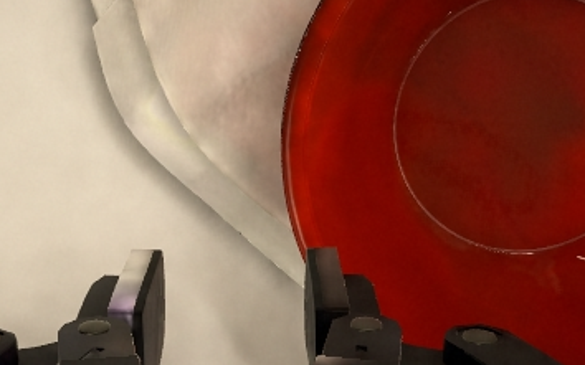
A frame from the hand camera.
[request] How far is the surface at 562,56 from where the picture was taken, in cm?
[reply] It's 32.7cm away.
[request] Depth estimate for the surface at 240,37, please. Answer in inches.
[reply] The camera is 12.5in from the surface at 240,37.
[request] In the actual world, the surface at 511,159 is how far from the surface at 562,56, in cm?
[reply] Looks like 3.7cm.
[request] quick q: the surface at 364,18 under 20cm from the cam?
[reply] no
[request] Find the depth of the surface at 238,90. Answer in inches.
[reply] I'd say 12.7in.
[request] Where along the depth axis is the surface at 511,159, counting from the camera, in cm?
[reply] I'd say 33.3cm.
